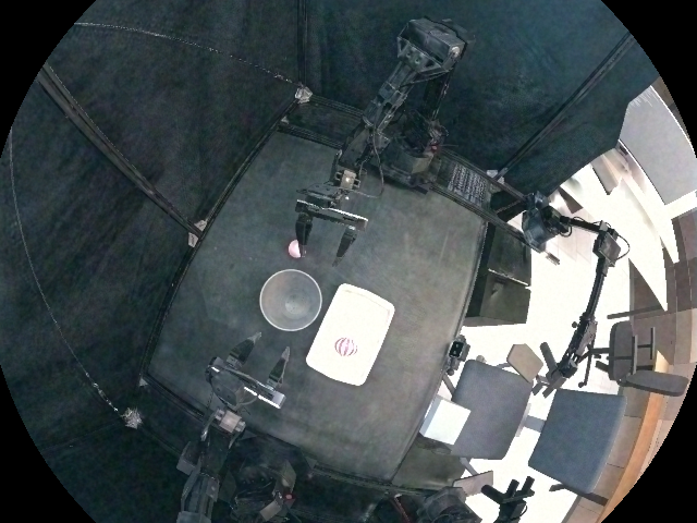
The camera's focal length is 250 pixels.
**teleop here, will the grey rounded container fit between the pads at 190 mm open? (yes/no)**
yes

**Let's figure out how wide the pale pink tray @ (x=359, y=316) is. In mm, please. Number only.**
150

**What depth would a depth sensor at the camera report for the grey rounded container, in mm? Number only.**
575

